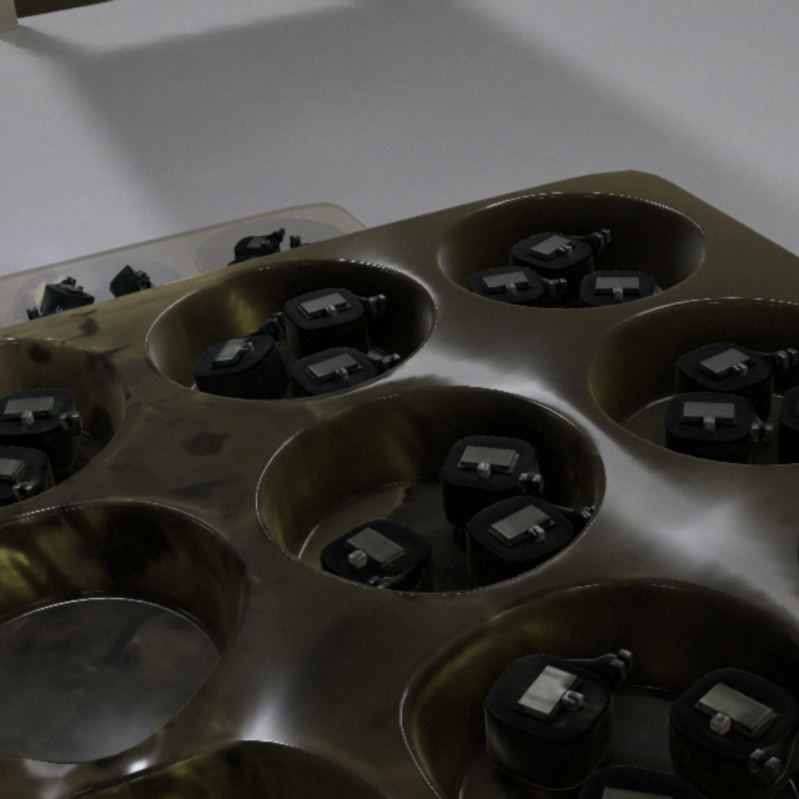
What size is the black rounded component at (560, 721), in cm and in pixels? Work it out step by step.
Physical size ~ 3.4 cm
Opposite edges: (557, 658), (564, 789)
Size in pixels = sqrt((564 - 557)**2 + (789 - 658)**2) = 131 px
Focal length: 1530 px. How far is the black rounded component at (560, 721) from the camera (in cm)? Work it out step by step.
Depth = focal length * physical size / size in pixels = 1530 * 3.4 / 131 = 39.7 cm
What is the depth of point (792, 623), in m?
0.39
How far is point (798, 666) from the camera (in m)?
0.39
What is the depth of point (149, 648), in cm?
45.7
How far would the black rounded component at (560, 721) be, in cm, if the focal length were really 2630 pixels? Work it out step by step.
Depth = focal length * physical size / size in pixels = 2630 * 3.4 / 131 = 68.3 cm
